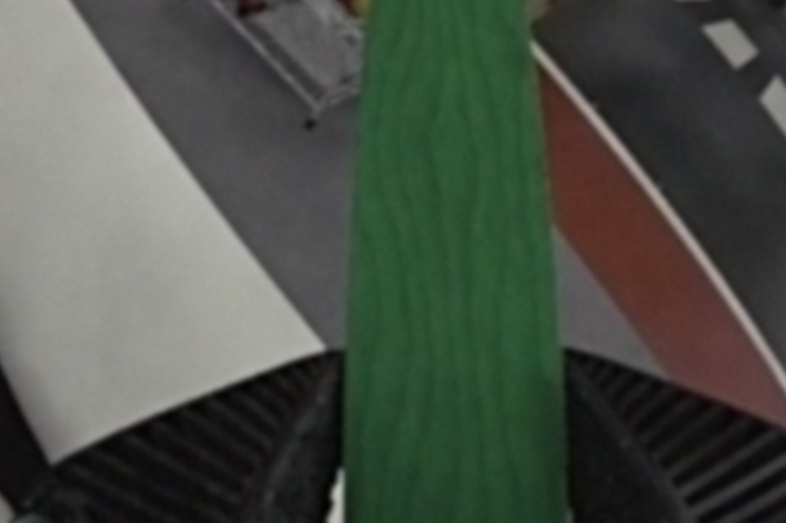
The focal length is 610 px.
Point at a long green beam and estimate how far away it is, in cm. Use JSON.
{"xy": [446, 99], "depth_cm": 9.8}
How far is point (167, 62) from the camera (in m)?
1.584
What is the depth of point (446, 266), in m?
0.088
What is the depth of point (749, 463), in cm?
6.2
